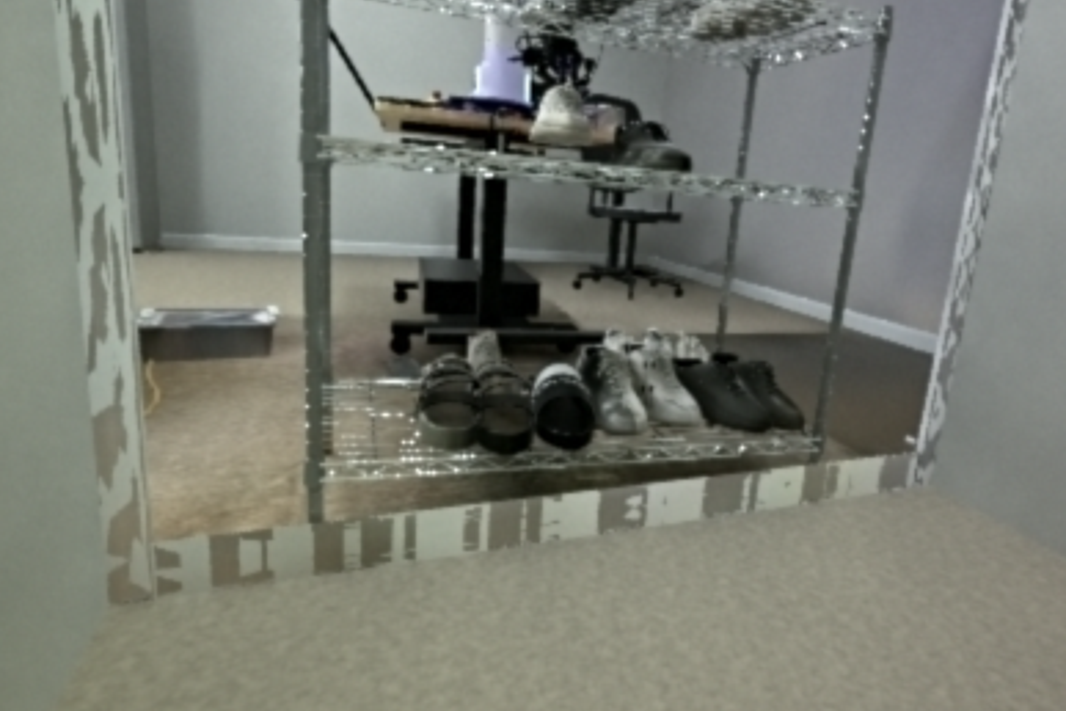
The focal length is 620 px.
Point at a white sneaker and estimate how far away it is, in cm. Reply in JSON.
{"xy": [560, 100], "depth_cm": 122.0}
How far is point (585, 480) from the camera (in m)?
1.197
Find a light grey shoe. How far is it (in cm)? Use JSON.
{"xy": [601, 370], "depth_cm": 112.0}
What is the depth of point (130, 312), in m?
0.698
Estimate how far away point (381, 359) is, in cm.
186.9
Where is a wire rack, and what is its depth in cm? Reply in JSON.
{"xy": [312, 45], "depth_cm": 73.0}
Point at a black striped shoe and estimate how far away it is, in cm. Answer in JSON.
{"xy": [560, 406], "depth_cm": 110.3}
